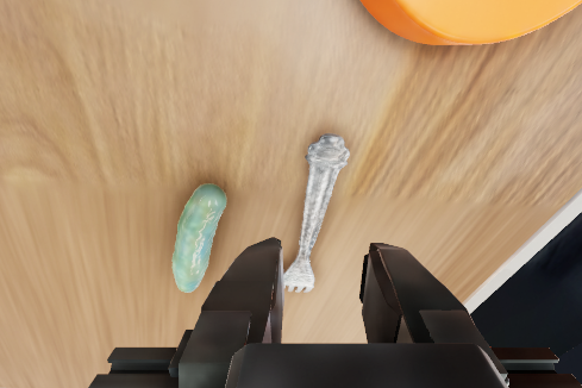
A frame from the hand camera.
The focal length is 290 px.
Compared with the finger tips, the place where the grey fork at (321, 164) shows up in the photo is higher.
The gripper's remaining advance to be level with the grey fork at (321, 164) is 2 in.
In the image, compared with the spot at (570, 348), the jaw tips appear higher.
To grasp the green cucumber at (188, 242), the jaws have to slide left.
